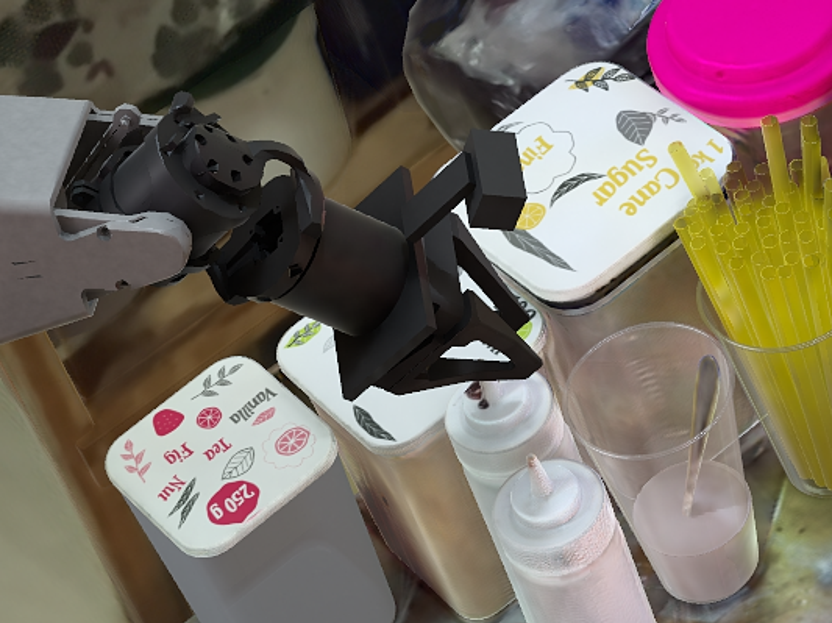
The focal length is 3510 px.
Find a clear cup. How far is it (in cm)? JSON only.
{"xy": [640, 437], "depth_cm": 194.6}
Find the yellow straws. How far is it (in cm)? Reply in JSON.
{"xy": [773, 267], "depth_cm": 181.8}
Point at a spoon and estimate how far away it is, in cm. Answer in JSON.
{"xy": [709, 400], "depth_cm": 189.7}
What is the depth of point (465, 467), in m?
1.838
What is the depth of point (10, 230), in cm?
161.5
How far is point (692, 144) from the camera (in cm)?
191.4
